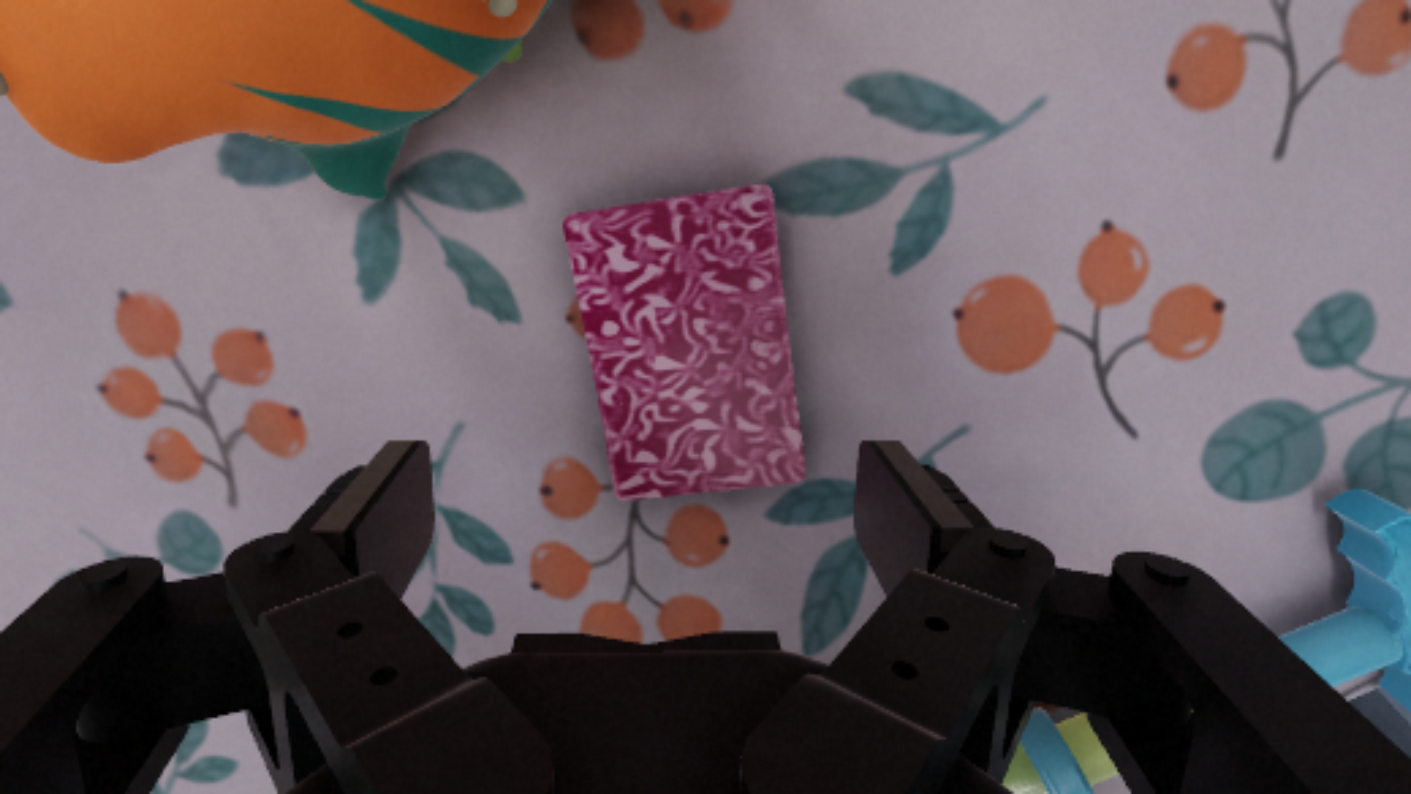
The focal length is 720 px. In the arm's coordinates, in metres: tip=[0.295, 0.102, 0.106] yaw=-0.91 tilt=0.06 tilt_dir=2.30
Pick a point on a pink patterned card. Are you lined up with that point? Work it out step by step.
Pink patterned card: at (648, 316)
Spot straight below the gripper: (658, 379)
Offset right in the image: about -0.003 m
Offset up in the image: about 0.019 m
Image right, in the arm's axes = (cos(yaw), sin(yaw)) = (cos(-0.91), sin(-0.91)) = (0.614, -0.790)
Image up, in the arm's axes = (-sin(yaw), cos(yaw)) = (0.790, 0.614)
Move = offset right * image right + offset up * image up = -0.003 * (0.614, -0.790) + 0.019 * (0.790, 0.614) = (0.013, 0.014) m
Goal = tip + move = (0.295, 0.102) + (0.013, 0.014) = (0.308, 0.116) m
Distance to move = sqrt(0.013^2 + 0.014^2) = 0.019 m
Lined up (within 0.02 m)? 0.019 < 0.02, so yes
